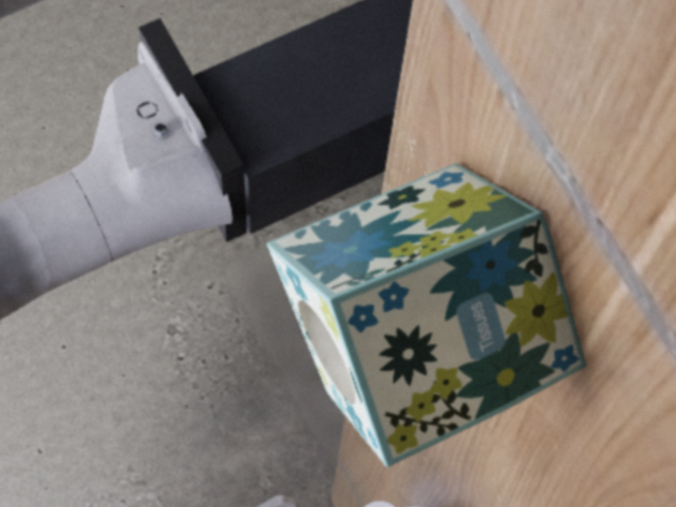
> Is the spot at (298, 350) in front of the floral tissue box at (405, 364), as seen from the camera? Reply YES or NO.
NO
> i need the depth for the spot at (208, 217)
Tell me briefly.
Estimated at 5.0 ft.
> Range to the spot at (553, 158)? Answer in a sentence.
The spot at (553, 158) sits about 2.4 ft away.
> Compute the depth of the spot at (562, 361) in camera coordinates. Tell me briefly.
2.6 ft or so.
